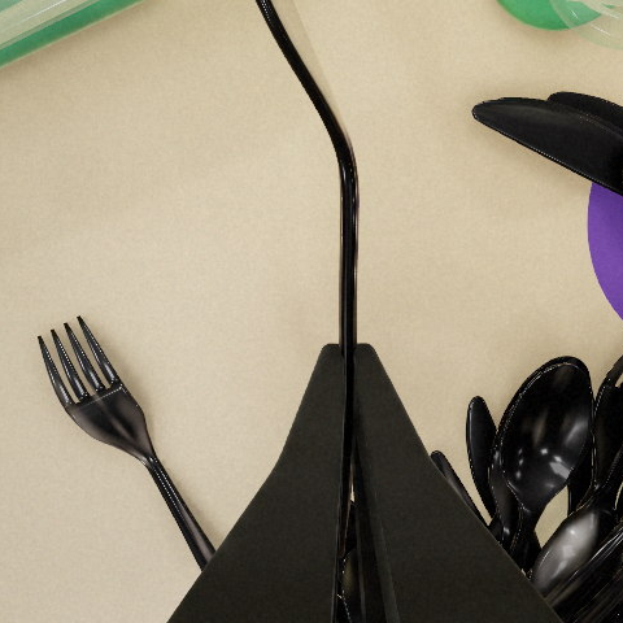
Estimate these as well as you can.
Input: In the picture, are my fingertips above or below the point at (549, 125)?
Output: below
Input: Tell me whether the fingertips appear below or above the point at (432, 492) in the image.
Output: above
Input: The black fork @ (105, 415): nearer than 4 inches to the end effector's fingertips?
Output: no
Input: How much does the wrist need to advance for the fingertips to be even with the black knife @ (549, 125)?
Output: 0.099 metres
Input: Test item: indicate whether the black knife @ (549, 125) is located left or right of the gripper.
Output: right
